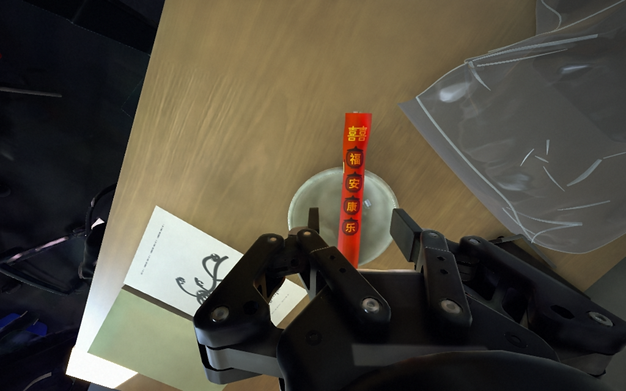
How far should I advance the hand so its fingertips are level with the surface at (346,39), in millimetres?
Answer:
about 143 mm
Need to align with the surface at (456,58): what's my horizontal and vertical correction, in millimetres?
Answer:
right: 136 mm / up: 137 mm
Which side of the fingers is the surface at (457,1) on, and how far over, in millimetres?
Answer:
right: 125 mm
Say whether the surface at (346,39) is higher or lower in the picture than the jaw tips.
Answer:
higher
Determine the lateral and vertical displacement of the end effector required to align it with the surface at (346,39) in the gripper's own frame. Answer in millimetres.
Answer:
right: 5 mm / up: 157 mm
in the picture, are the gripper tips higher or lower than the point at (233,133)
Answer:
lower
